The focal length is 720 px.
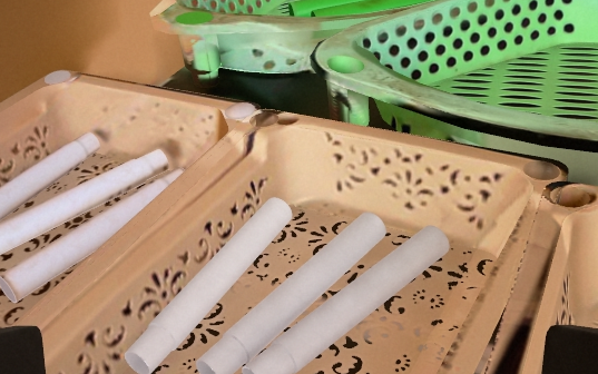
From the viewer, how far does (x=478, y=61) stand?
0.592 metres

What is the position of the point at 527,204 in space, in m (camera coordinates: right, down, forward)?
(0.113, 0.009, 0.360)

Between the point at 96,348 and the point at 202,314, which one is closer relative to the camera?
the point at 96,348

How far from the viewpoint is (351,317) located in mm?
359

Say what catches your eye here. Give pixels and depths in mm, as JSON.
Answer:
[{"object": "white tube", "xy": [284, 348], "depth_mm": 339}]

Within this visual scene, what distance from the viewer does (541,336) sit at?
30.5 centimetres

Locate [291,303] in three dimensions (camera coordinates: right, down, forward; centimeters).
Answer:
(-0.4, 6.0, 36.7)

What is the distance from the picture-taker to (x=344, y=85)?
0.485 meters

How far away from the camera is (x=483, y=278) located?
0.391 meters

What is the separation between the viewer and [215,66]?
0.618 meters

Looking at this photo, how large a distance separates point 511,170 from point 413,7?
23.2cm

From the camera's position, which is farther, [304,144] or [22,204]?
[22,204]

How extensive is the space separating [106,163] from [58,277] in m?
0.128

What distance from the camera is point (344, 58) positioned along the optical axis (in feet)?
1.679

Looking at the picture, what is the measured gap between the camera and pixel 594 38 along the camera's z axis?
2.006 feet

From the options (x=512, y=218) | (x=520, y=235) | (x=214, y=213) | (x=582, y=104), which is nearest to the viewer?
(x=520, y=235)

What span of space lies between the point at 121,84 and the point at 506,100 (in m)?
0.287

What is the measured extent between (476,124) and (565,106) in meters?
0.143
